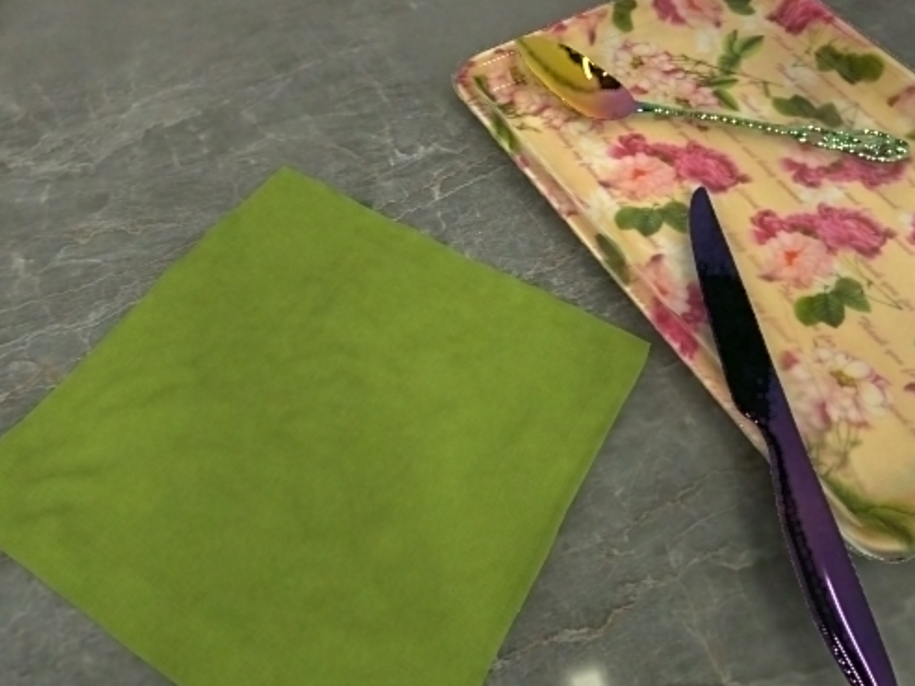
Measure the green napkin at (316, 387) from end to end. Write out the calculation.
Real size: about 20.2 cm
Endpoints: (169, 678), (400, 223)
Size in the image = sqrt((400 - 169)^2 + (678 - 223)^2) = 510 px
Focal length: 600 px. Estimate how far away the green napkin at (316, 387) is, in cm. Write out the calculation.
Depth = focal length * real size / size in the image = 600 * 20.2 / 510 = 23.8 cm
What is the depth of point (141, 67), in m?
0.336
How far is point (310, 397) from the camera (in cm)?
24.5
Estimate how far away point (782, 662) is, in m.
0.206
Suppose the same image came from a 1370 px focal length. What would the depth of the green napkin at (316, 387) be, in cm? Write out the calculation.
Depth = focal length * real size / size in the image = 1370 * 20.2 / 510 = 54.3 cm
